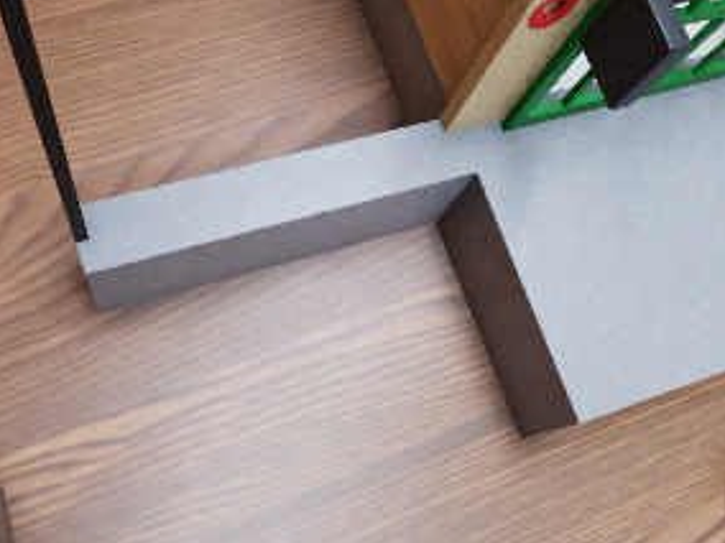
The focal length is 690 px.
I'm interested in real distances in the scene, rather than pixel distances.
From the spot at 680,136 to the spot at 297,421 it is 0.236 meters.
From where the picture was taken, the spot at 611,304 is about 0.335 meters away.
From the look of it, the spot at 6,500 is 0.279 meters from the camera.
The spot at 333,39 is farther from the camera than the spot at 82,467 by 0.123 meters.
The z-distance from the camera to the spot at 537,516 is 0.344 meters.
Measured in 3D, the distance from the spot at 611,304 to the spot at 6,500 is 0.290 meters.
